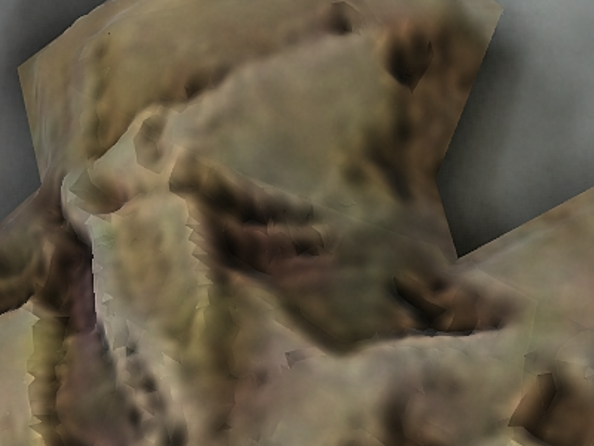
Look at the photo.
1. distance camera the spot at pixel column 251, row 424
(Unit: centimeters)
11.9
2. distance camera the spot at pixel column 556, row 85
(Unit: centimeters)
16.5
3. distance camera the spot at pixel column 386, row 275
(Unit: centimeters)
13.4
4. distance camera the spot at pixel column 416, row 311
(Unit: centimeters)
13.6
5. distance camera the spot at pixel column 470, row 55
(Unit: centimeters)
15.3
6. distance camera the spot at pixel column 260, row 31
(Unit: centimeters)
13.7
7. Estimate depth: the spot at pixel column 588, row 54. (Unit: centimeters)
16.5
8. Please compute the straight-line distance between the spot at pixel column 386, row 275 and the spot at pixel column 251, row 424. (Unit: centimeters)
2.3
